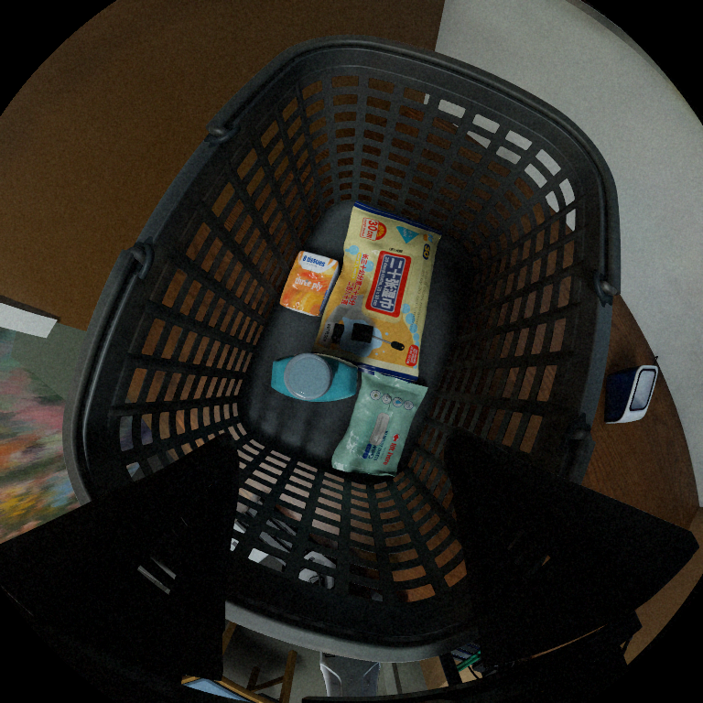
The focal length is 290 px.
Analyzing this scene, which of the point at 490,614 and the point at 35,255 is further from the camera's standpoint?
the point at 35,255

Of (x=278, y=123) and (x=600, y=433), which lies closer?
(x=278, y=123)

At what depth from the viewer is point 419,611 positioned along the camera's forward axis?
5.21 inches

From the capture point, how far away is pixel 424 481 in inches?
10.96

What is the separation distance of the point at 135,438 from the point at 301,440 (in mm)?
223

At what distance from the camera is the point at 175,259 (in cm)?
15.4

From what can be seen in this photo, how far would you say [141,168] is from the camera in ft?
0.801

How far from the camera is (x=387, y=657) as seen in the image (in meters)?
0.101

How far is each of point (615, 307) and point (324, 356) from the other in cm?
61.3

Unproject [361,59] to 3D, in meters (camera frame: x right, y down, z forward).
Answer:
(0.009, -0.262, 0.167)

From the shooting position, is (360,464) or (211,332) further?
(360,464)

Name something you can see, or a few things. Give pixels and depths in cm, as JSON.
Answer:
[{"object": "light green wet wipes pack", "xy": [386, 434], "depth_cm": 33.3}, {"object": "white barcode scanner", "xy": [632, 397], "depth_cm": 33.4}, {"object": "grey plastic basket", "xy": [302, 428], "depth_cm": 36.2}]

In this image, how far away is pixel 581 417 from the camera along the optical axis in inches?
5.03

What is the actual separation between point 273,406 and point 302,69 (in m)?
0.376

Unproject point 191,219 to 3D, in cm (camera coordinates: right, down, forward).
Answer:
(-10.2, -8.5, 15.4)

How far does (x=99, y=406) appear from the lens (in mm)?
129

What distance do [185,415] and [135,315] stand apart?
12.3cm

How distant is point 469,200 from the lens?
1.430ft
